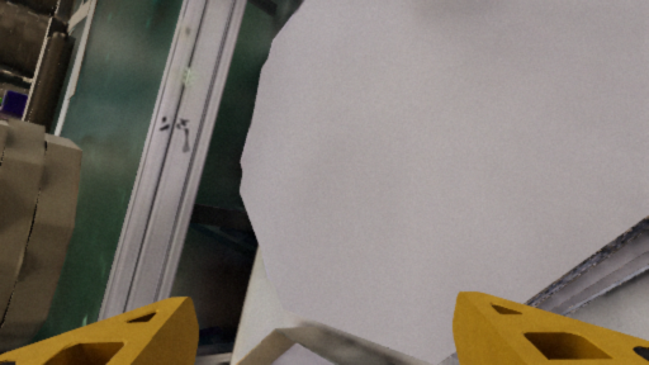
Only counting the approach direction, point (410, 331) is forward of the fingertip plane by ten centimetres.
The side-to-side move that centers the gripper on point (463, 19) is ten centimetres right.
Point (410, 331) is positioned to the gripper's right.
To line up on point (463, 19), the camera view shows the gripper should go up.
